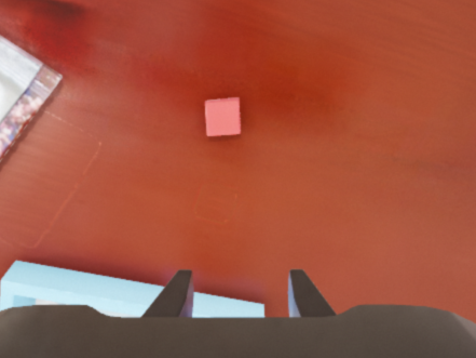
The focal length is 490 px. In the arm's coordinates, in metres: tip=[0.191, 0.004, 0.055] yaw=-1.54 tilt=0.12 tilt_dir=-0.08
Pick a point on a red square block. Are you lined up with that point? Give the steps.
Red square block: at (220, 113)
Spot straight below the gripper: (240, 156)
Error right in the image ≈ -0.009 m
Error up in the image ≈ 0.023 m
Image right, in the arm's axes = (cos(yaw), sin(yaw)) = (cos(-1.54), sin(-1.54)) = (0.031, -1.000)
Image up, in the arm's axes = (-sin(yaw), cos(yaw)) = (1.000, 0.031)
Move = error right × image right + error up × image up = -0.009 × (0.031, -1.000) + 0.023 × (1.000, 0.031) = (0.023, 0.010) m
New position = tip + move = (0.191, 0.004) + (0.023, 0.010) = (0.214, 0.014) m
Distance to move = √(0.023² + 0.010²) = 0.025 m
Lined up (within 0.02 m)? 0.025 ≥ 0.02, so no
